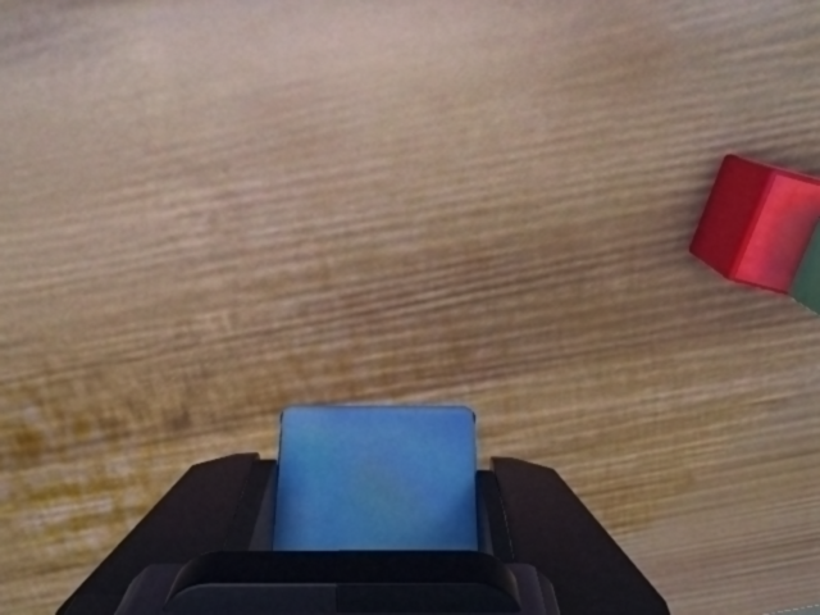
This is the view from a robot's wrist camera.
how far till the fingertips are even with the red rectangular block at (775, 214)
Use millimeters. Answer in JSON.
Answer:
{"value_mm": 81}
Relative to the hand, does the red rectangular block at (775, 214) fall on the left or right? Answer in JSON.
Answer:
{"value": "right"}
